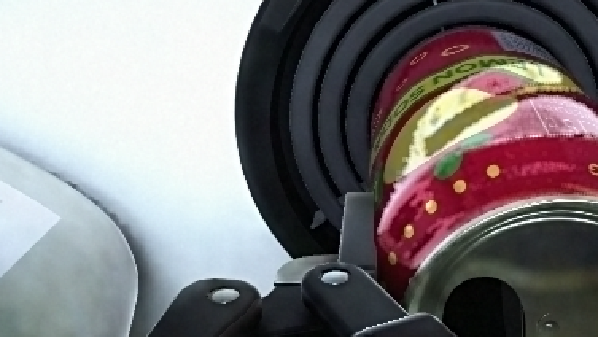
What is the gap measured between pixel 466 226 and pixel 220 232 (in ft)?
0.700

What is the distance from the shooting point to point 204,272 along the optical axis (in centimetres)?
32.6

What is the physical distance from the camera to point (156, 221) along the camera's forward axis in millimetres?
319

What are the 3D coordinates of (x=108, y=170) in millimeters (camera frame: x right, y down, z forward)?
(-81, 1, 313)

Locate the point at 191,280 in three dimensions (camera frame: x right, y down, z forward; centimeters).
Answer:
(-4.9, 5.2, 32.8)

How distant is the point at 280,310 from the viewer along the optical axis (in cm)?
12.1

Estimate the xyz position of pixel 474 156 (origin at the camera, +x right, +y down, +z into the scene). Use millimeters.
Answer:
(31, -2, 126)

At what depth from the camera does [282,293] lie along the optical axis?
0.416 ft

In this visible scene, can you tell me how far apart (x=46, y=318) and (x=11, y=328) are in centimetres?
1.5

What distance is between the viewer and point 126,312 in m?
0.286

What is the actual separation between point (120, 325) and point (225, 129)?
3.50 inches

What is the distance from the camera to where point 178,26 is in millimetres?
289

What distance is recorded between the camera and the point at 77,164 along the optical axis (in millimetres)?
314

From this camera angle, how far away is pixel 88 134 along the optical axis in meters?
0.308

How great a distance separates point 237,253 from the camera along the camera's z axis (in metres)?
0.321

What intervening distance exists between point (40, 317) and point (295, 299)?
13.5 cm
